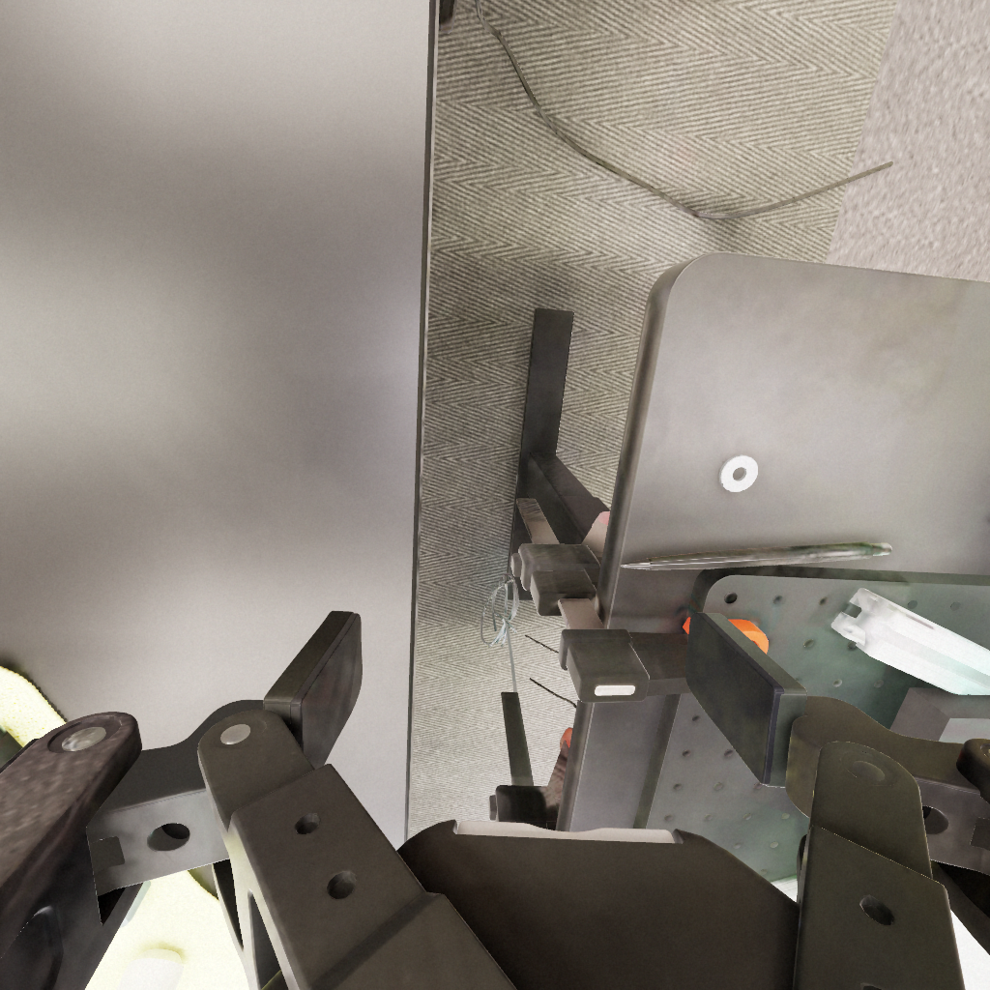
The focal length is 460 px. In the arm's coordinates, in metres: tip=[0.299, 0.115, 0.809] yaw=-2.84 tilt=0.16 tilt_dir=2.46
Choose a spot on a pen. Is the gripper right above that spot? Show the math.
Pen: pixel (769, 553)
Where the gripper would land: (461, 382)
Gap right in the image ≈ 0.138 m
Gap up in the image ≈ -0.022 m
Image right, in the arm's axes = (cos(yaw), sin(yaw)) = (cos(-2.84), sin(-2.84)) = (-0.955, -0.297)
Image up, in the arm's axes = (-sin(yaw), cos(yaw)) = (0.297, -0.955)
Move = gap right × image right + gap up × image up = 0.138 × (-0.955, -0.297) + (-0.022) × (0.297, -0.955) = (-0.138, -0.020) m
Goal = tip + move = (0.299, 0.115) + (-0.138, -0.020) = (0.161, 0.095) m
Length of the move = √((-0.138)² + (-0.020)²) = 0.139 m
Lined up (within 0.02 m)? 0.139 ≥ 0.02, so no
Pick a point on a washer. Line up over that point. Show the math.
Washer: pixel (725, 482)
Where the gripper would land: (461, 382)
Gap right in the image ≈ 0.112 m
Gap up in the image ≈ 0.014 m (as if seen from straight overhead; perspective puts the point's pixel below the landing spot)
Image right, in the arm's axes = (cos(yaw), sin(yaw)) = (cos(-2.84), sin(-2.84)) = (-0.955, -0.297)
Image up, in the arm's axes = (-sin(yaw), cos(yaw)) = (0.297, -0.955)
Move = gap right × image right + gap up × image up = 0.112 × (-0.955, -0.297) + 0.014 × (0.297, -0.955) = (-0.103, -0.047) m
Goal = tip + move = (0.299, 0.115) + (-0.103, -0.047) = (0.196, 0.068) m
Length of the move = √((-0.103)² + (-0.047)²) = 0.113 m
Lined up before moving (within 0.02 m)? 0.113 ≥ 0.02, so no
